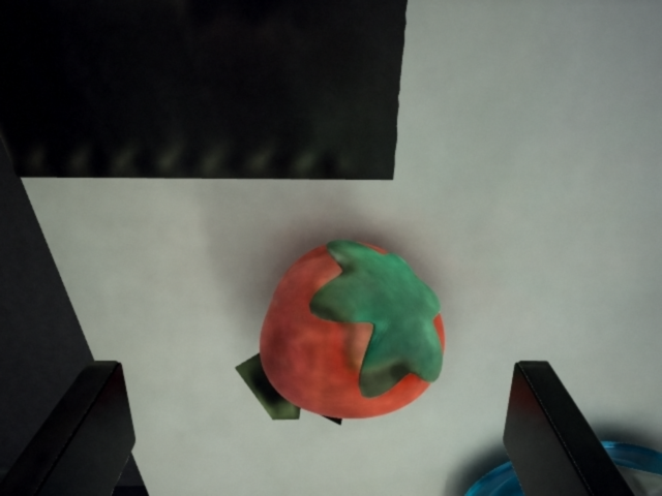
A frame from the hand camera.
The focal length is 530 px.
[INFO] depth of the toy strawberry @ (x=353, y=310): 122 millimeters.
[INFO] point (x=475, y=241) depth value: 163 millimeters.
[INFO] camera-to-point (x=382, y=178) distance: 149 millimeters.
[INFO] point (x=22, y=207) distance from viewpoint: 1048 millimeters.
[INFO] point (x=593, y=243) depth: 163 millimeters.
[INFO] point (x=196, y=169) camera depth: 148 millimeters.
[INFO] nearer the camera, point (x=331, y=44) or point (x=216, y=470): Point (x=331, y=44).
